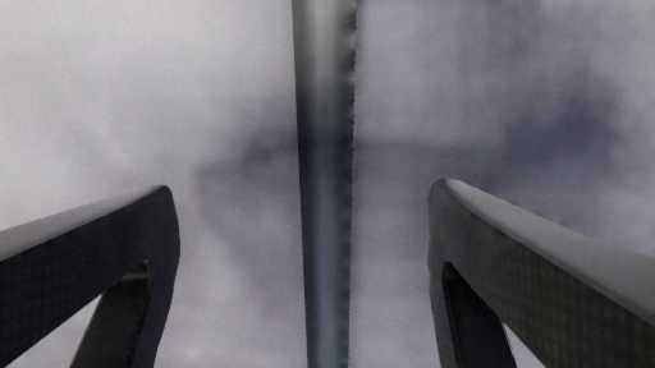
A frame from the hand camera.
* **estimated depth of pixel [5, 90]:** 8.7 cm.
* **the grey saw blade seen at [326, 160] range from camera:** 9.1 cm.
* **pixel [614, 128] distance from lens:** 8.8 cm.
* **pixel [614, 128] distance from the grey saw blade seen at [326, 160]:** 5.3 cm.
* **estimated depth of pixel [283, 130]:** 9.0 cm.
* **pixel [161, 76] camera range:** 8.5 cm.
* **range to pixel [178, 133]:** 9.0 cm.
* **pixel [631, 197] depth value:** 9.6 cm.
